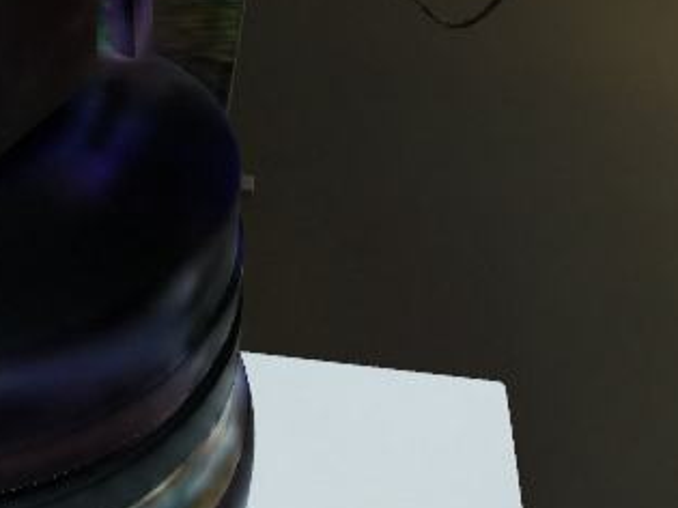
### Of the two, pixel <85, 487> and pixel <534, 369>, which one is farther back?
Pixel <534, 369>

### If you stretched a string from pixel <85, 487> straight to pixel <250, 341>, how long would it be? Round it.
About 1.4 meters

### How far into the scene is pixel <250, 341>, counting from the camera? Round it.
About 1.5 meters

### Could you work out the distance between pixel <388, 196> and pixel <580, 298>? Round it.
About 0.5 meters

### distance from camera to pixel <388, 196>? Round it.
About 1.9 meters

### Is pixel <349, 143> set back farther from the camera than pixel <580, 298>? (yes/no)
Yes

